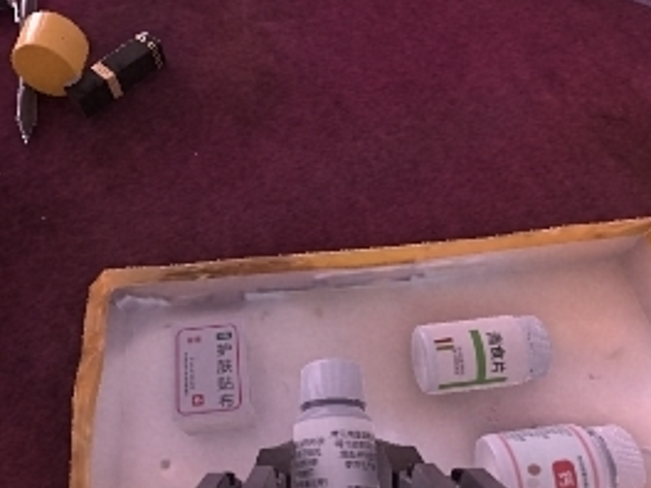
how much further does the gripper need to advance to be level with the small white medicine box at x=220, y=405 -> 7 millimeters
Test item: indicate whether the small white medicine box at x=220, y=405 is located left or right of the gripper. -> left
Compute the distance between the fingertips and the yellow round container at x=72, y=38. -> 310 millimeters
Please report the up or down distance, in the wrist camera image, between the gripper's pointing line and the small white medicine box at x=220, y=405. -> 15 millimeters up
